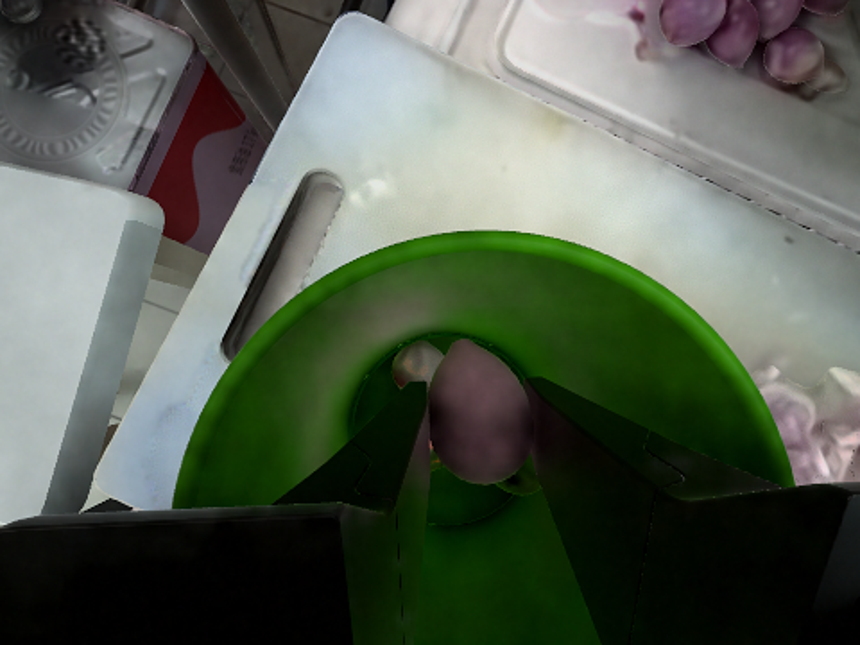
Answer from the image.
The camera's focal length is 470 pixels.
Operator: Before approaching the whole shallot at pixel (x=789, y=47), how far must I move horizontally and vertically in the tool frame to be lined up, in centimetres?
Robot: It's 15cm to the right and 10cm up.
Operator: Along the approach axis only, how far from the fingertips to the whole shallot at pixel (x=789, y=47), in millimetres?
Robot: The whole shallot at pixel (x=789, y=47): 124mm.
